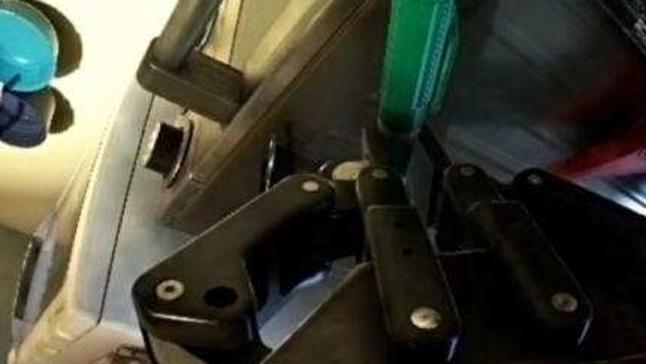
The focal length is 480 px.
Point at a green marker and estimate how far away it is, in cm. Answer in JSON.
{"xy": [426, 30], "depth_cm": 11.7}
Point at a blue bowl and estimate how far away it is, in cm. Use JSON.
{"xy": [20, 29], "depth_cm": 47.5}
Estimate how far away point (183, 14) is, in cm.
18.3
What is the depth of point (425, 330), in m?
0.067
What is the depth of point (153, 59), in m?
0.199
